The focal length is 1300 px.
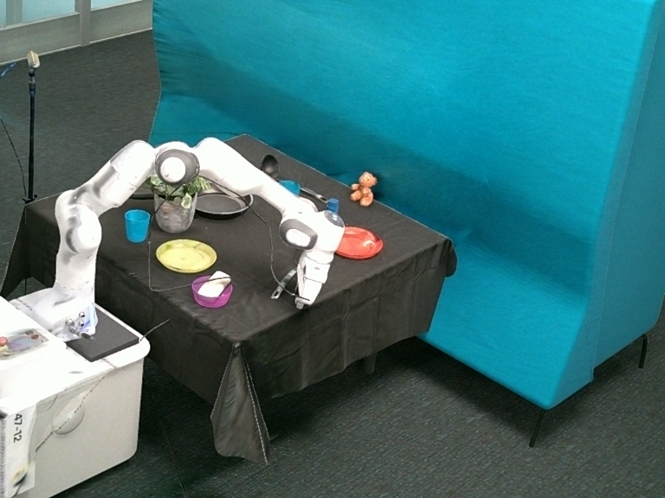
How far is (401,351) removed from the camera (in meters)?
4.731

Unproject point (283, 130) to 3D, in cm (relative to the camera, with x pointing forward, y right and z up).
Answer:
(472.0, -17.7, 42.8)

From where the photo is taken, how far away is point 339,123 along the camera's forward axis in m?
4.470

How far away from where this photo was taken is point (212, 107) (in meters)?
4.962

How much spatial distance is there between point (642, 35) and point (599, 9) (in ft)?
0.476

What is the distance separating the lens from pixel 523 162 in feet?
13.083

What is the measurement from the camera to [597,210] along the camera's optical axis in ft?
12.683

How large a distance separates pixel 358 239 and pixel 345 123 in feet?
1.472

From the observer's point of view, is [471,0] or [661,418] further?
[661,418]

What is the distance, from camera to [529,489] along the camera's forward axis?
412.8 centimetres

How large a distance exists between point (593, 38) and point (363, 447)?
148.9 cm

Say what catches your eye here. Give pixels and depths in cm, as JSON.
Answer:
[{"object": "red plate", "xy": [363, 239], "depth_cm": 425.8}, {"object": "blue cup", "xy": [134, 219], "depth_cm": 408.7}, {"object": "brown teddy bear", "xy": [364, 194], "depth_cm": 449.0}, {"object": "yellow plate", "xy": [184, 254], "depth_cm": 403.2}]

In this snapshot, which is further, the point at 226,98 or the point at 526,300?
the point at 226,98

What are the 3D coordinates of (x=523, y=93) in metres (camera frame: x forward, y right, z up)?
(3.912, 0.573, 0.467)

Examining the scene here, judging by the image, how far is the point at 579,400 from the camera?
459.4cm

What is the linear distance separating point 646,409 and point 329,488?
126.9cm

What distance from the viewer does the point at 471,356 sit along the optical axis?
435.5 centimetres
